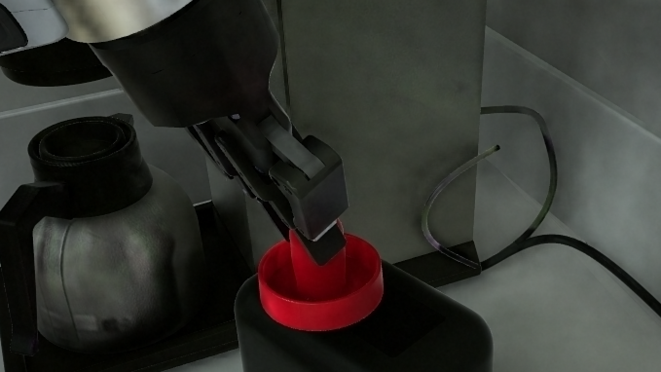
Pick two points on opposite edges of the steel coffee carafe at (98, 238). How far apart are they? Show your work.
True span ~ 20.6 cm
Edges: (82, 116), (114, 353)
Span in the image = sqrt((114 - 82)**2 + (353 - 116)**2) = 239 px
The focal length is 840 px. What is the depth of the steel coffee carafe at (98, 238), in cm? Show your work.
Distance from the camera = focal length * true span / span in the image = 840 * 20.6 / 239 = 72.4 cm
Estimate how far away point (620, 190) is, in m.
0.794
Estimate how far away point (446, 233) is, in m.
0.784
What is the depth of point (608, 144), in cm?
79.1
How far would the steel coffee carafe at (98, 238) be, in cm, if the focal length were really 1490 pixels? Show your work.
Distance from the camera = focal length * true span / span in the image = 1490 * 20.6 / 239 = 128.4 cm
